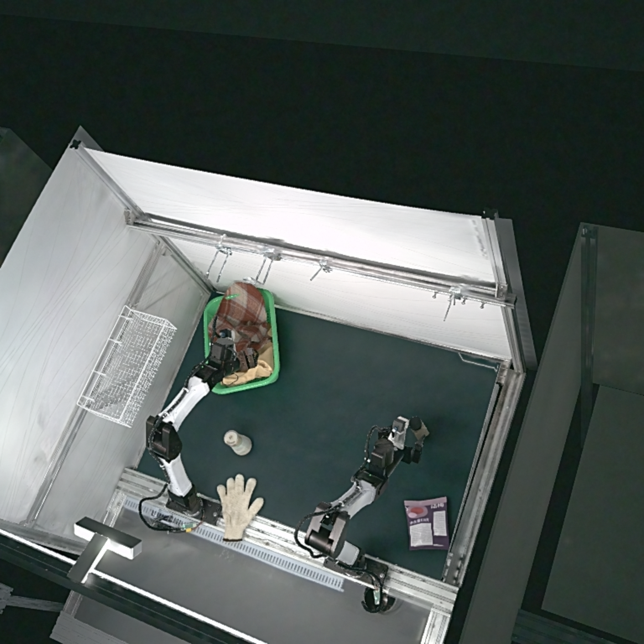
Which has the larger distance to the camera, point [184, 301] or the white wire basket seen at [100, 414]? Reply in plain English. Point [184, 301] is deeper.
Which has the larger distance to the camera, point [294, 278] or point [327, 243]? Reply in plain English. Point [294, 278] is deeper.
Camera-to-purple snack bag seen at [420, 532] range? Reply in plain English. About 8 ft from the camera.
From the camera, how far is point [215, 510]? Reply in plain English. Roughly 9 ft.
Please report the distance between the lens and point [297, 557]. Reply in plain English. It's 8 ft away.
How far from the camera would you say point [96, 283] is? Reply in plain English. 8 ft or so.
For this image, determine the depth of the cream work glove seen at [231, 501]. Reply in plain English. 9 ft from the camera.
